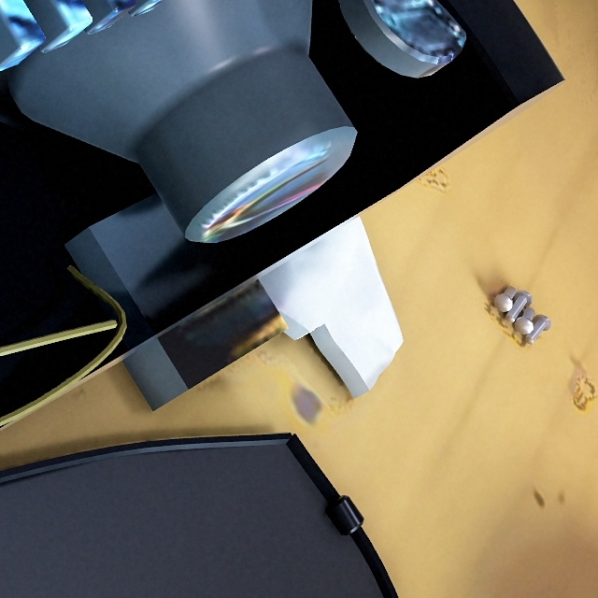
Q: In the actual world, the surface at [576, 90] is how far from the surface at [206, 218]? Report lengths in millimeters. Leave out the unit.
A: 247
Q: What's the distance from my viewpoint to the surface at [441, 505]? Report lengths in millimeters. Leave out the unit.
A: 580
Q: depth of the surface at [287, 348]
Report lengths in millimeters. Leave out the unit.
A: 566
